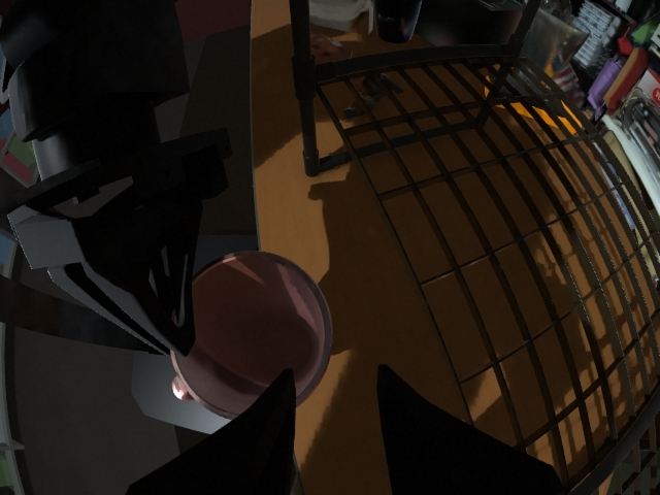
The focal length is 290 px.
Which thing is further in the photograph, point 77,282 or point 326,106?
point 326,106

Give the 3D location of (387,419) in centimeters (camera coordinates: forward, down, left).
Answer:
(8.6, 5.9, -2.0)

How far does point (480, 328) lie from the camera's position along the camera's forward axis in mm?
142

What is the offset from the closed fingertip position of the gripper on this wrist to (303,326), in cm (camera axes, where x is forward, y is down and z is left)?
(12.0, 1.2, 2.3)

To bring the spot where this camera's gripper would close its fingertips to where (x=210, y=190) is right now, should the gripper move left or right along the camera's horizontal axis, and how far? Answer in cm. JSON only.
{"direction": "left", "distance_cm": 5.1}

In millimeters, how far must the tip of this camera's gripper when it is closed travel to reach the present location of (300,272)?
57

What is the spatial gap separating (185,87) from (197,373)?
143mm

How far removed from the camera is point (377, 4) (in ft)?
1.263

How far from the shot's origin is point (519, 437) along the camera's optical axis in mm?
114

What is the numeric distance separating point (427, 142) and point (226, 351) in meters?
0.202

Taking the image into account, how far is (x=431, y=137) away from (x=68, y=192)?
0.375m

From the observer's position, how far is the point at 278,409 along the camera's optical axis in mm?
72

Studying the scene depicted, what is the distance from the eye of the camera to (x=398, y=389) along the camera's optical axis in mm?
76

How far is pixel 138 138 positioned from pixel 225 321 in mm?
135

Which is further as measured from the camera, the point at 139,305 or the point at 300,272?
the point at 300,272

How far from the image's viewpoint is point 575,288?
0.459 feet

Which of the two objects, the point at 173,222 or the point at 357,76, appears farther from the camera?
the point at 357,76

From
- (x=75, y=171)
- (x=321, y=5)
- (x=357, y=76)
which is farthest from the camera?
(x=321, y=5)

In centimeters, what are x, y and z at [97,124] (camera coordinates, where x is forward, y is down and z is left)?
(6.7, -4.1, 7.7)

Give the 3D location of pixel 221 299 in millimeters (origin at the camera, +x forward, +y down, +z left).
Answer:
(171, 33, 69)

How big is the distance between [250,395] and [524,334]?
0.554 ft

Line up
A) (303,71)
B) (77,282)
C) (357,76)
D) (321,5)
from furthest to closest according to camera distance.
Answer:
(321,5)
(357,76)
(303,71)
(77,282)

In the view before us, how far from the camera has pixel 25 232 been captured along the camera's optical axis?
0.232 feet

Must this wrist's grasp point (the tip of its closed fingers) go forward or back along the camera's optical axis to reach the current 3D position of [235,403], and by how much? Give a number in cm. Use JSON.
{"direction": "forward", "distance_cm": 3.0}

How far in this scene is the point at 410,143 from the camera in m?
0.341

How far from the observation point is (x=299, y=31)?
6.48 inches

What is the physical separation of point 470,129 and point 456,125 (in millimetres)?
26
